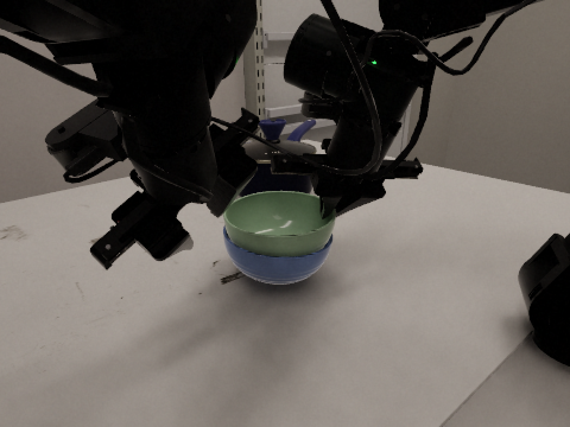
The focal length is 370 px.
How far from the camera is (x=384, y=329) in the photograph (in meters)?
0.38

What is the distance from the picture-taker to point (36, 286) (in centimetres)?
44.5

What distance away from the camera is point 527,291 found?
35.0 centimetres

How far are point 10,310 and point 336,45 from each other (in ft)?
1.47

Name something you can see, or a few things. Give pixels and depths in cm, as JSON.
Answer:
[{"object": "blue bowl", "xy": [282, 271], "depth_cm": 40.3}, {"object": "green bowl", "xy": [246, 227], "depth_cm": 48.7}]

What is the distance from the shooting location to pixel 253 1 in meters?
0.24

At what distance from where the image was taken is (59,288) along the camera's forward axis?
0.44m

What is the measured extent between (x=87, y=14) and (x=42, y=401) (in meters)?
0.31

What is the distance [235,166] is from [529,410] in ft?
0.98

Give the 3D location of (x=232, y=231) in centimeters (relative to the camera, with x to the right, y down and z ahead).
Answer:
(-5.9, 2.1, 40.9)

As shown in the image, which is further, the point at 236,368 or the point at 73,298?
the point at 73,298

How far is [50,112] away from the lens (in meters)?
1.11

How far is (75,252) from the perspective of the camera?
527 millimetres

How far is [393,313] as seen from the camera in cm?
40.3

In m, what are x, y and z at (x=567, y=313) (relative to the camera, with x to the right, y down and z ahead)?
(0.226, 0.081, 0.318)

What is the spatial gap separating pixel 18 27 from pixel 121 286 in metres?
0.35

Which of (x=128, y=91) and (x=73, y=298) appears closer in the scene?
(x=128, y=91)

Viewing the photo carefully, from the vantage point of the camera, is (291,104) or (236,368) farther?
(291,104)
